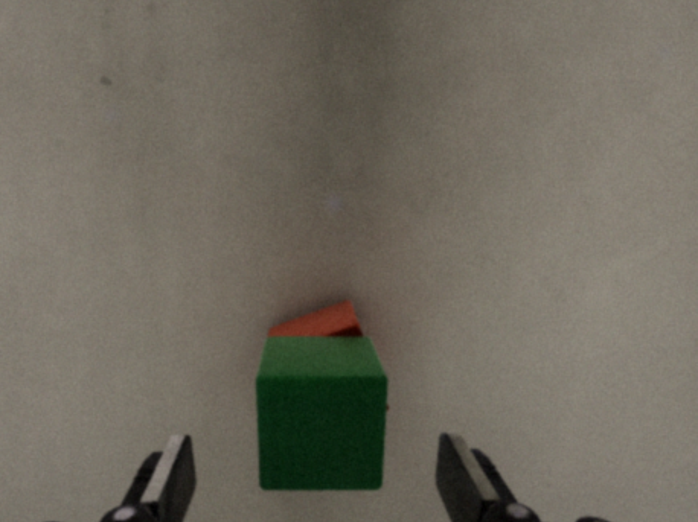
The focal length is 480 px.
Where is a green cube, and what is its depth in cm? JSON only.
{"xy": [319, 419], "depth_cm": 18.2}
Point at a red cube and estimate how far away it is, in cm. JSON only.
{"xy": [337, 318], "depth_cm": 24.2}
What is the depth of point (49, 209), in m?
0.257
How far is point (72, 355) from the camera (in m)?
0.281
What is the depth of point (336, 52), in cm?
23.6
